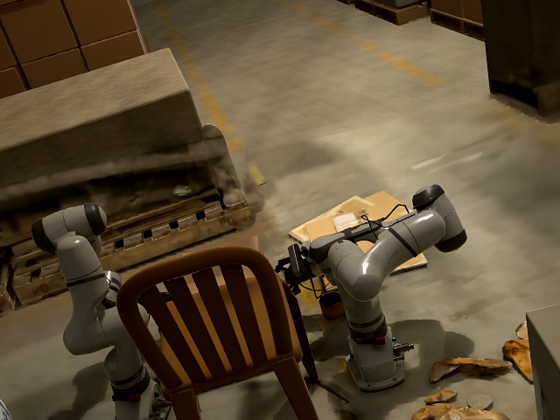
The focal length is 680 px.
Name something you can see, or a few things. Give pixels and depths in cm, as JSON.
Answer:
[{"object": "brown chair", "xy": [258, 305], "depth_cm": 181.7}, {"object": "flattened cardboard sheet", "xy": [352, 206], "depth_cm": 304.9}, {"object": "large grey-brown block", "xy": [118, 158], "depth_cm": 299.6}, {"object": "wooden pallet", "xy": [231, 220], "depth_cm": 313.7}]

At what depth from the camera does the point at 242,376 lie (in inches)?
63.67

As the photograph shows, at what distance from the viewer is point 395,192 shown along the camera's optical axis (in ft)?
10.145

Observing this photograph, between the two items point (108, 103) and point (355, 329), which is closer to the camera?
point (355, 329)

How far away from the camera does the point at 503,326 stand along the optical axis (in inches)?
84.11

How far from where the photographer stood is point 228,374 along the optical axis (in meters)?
1.614

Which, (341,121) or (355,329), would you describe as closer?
(355,329)

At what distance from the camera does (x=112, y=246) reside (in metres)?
3.080

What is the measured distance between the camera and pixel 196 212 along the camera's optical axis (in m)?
3.155

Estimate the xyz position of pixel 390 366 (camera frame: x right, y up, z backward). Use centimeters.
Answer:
(33.2, -46.8, -202.3)

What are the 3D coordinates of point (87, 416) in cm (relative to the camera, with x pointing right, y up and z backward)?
(-64.3, -69.0, -227.5)

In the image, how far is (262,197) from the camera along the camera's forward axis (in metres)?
3.402

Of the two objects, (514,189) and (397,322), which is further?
(514,189)

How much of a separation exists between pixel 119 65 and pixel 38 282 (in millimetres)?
1310

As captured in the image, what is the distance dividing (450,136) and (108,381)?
2.070 metres

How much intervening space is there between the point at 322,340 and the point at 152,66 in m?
1.851

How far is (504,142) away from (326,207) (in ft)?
3.071

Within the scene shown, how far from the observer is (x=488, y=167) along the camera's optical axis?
3.077 metres
